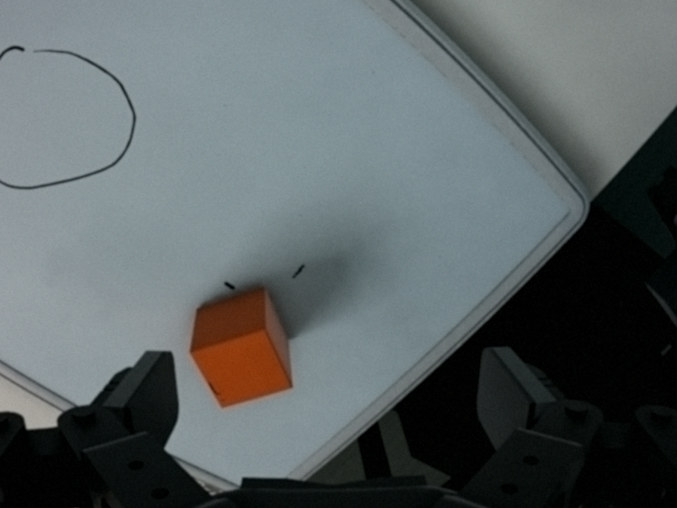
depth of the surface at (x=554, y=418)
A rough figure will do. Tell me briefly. About 0.10m from the camera.
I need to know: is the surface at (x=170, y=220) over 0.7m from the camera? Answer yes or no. No
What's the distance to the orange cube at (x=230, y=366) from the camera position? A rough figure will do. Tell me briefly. About 0.32m from the camera.
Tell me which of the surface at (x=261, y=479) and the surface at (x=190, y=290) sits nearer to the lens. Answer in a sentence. That's the surface at (x=261, y=479).
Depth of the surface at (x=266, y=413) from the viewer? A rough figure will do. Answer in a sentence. The camera is 0.41m from the surface at (x=266, y=413).
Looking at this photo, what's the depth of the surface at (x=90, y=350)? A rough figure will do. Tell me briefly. Around 0.36m.
